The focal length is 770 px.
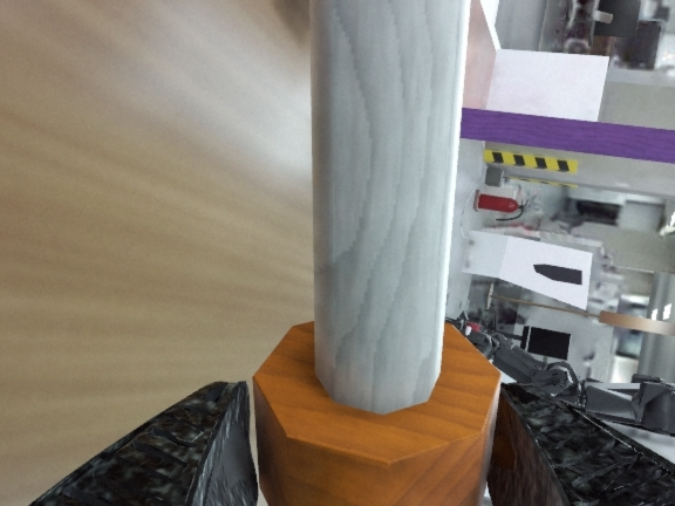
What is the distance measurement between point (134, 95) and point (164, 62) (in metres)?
0.025

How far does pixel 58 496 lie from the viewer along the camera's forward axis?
0.261 ft

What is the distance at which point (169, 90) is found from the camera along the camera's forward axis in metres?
0.329

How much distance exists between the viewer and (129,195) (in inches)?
12.40

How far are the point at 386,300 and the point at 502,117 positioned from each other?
479 millimetres

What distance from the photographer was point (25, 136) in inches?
10.03

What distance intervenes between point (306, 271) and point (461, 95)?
44.1 centimetres

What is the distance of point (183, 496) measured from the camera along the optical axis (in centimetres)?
7.9

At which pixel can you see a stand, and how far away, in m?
[485, 129], 0.540 m

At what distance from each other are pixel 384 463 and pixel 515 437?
0.021 metres

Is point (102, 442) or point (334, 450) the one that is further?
point (102, 442)

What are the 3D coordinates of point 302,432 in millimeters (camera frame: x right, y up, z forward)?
(-4, -21, 89)

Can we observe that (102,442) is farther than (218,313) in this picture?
No

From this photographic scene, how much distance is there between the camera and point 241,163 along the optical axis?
404 mm

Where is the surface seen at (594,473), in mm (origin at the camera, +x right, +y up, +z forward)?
(28, -24, 84)

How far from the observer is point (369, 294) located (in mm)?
85

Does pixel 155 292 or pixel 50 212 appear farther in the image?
pixel 155 292

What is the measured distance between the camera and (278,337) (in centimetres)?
49.3
